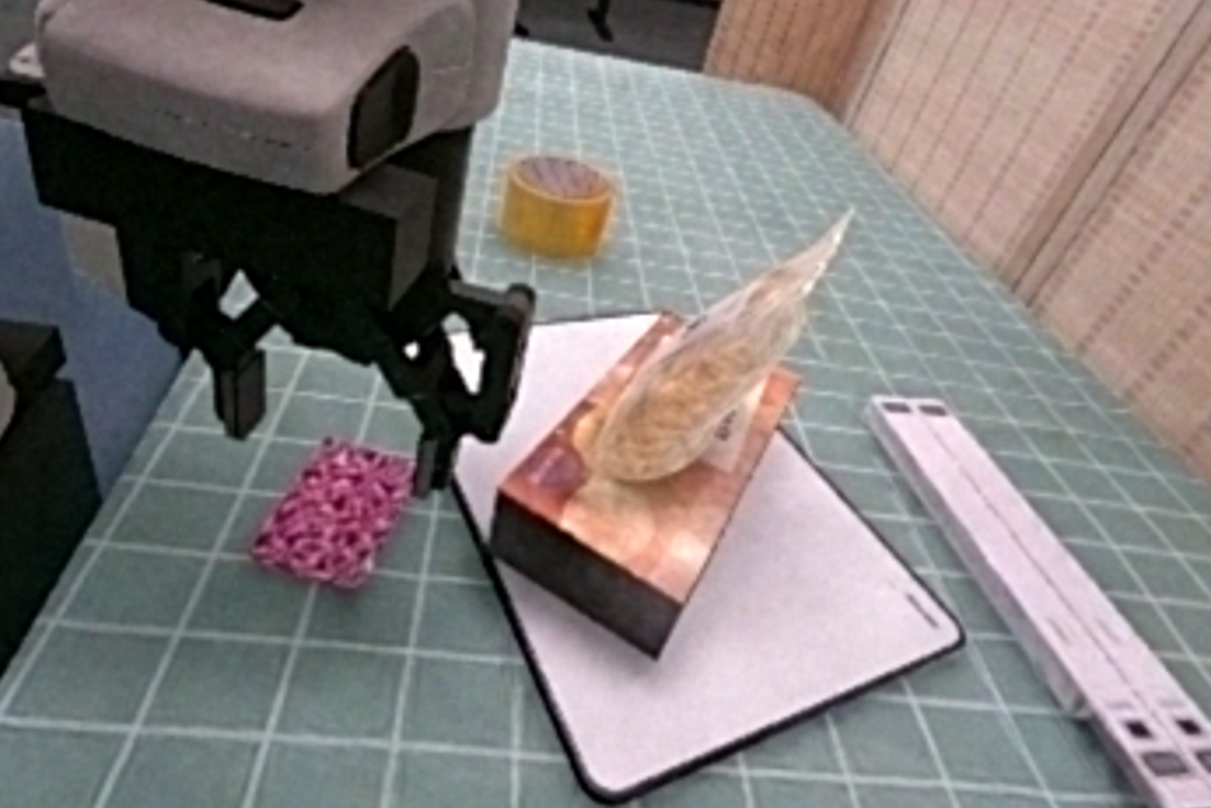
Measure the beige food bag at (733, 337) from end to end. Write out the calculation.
True span ≈ 16.8 cm
Opposite edges: (612, 475), (837, 220)
Span in the image = √((837 − 612)² + (475 − 220)²) = 340 px
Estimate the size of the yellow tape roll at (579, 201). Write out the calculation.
True span ≈ 8.9 cm
Opposite edges: (504, 195), (608, 221)
Span in the image = √((608 − 504)² + (221 − 195)²) = 107 px
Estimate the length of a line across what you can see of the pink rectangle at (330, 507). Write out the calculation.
True span ≈ 5.7 cm
Opposite edges: (290, 487), (388, 536)
Span in the image = √((388 − 290)² + (536 − 487)²) = 110 px
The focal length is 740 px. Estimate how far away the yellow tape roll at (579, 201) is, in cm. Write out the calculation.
Depth = focal length × true span / span in the image = 740 × 8.9 / 107 = 61.6 cm
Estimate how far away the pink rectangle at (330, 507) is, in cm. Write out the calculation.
Depth = focal length × true span / span in the image = 740 × 5.7 / 110 = 38.3 cm
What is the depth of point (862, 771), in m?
0.32
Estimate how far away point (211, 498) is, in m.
0.36
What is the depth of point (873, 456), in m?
0.49
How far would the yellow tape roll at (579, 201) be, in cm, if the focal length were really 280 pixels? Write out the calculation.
Depth = focal length × true span / span in the image = 280 × 8.9 / 107 = 23.3 cm
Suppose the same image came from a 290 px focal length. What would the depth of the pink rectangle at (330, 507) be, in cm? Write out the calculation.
Depth = focal length × true span / span in the image = 290 × 5.7 / 110 = 15.0 cm
